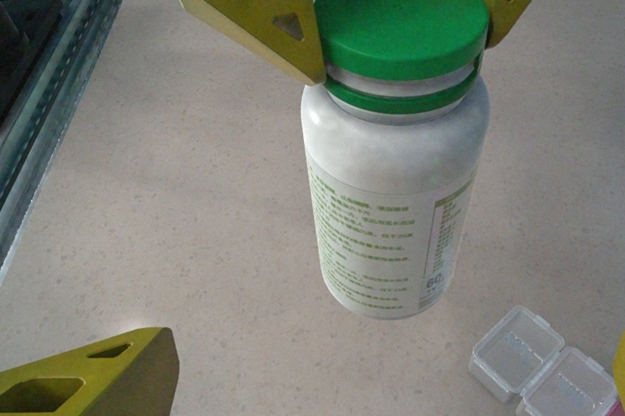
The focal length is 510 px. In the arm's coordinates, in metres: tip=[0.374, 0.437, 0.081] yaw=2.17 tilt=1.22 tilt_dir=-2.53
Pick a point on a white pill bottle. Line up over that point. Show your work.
White pill bottle: at (368, 149)
Where the gripper would land: below the image
Gap right in the image ≈ -0.005 m
Gap up in the image ≈ 0.039 m
Image right, in the arm's axes = (cos(yaw), sin(yaw)) = (cos(2.17), sin(2.17)) = (-0.564, 0.826)
Image up, in the arm's axes = (-sin(yaw), cos(yaw)) = (-0.826, -0.564)
Move = gap right × image right + gap up × image up = -0.005 × (-0.564, 0.826) + 0.039 × (-0.826, -0.564) = (-0.029, -0.026) m
Target = tip + move = (0.374, 0.437) + (-0.029, -0.026) = (0.345, 0.411) m
Length of the move = √((-0.029)² + (-0.026)²) = 0.039 m
Already lined up (within 0.02 m)? 0.039 ≥ 0.02, so no
